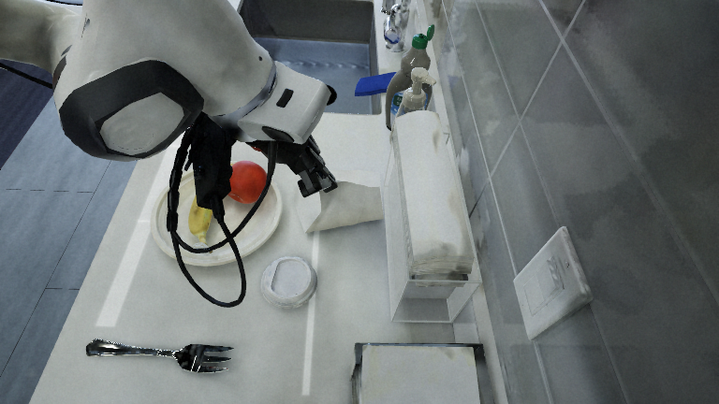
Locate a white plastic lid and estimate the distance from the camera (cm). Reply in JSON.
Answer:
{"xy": [283, 282], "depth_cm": 62.5}

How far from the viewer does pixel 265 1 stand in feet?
4.117

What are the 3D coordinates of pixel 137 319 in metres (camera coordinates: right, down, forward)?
(-0.336, 0.178, 0.589)

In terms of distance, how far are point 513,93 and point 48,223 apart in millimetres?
1916

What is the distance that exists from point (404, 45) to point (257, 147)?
2.584 feet

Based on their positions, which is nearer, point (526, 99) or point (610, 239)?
point (610, 239)

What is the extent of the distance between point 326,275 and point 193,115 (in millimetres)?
381

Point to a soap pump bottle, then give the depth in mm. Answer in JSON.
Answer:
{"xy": [418, 76], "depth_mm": 698}

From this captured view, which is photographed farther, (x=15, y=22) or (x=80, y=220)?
(x=80, y=220)

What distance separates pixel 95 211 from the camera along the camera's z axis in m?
1.694

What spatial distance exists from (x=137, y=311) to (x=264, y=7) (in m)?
1.050

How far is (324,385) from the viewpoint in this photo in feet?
1.813

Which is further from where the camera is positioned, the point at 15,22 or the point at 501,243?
the point at 501,243

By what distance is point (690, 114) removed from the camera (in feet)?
0.769

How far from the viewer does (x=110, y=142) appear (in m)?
0.320

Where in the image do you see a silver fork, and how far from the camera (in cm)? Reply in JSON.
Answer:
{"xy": [188, 360], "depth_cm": 55.4}

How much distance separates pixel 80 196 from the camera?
5.689 ft

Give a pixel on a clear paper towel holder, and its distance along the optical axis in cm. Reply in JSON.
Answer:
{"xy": [437, 297], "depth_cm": 53.6}

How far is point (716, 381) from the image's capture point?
0.213 metres

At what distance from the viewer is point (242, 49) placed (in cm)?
34.0

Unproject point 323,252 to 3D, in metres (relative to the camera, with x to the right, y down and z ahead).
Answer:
(-0.063, 0.087, 0.679)
